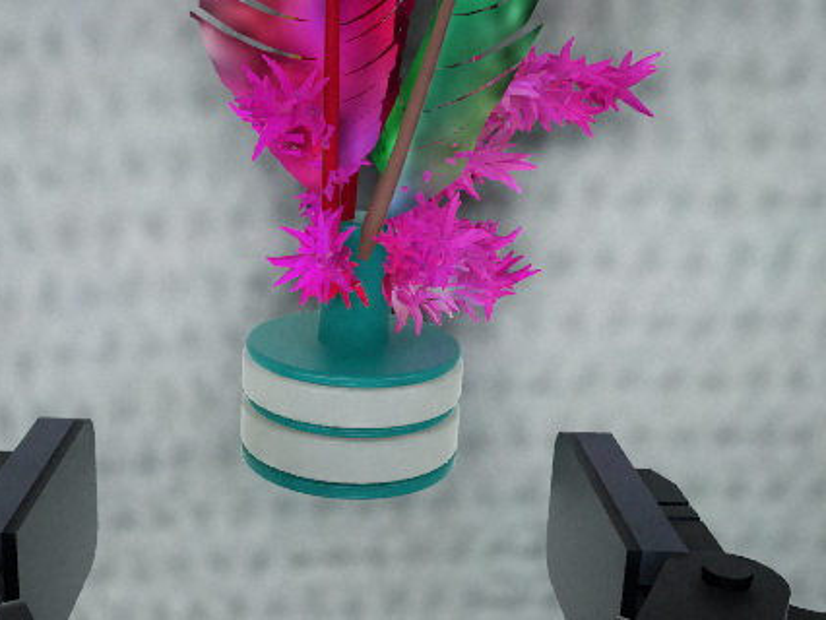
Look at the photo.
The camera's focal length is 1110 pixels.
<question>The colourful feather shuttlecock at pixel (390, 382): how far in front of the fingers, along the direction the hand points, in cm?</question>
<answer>Around 1.9 centimetres</answer>
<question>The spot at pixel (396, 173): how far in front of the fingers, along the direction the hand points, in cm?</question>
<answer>Around 2.7 centimetres</answer>
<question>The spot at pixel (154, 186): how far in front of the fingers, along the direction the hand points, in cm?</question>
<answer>Around 5.8 centimetres</answer>
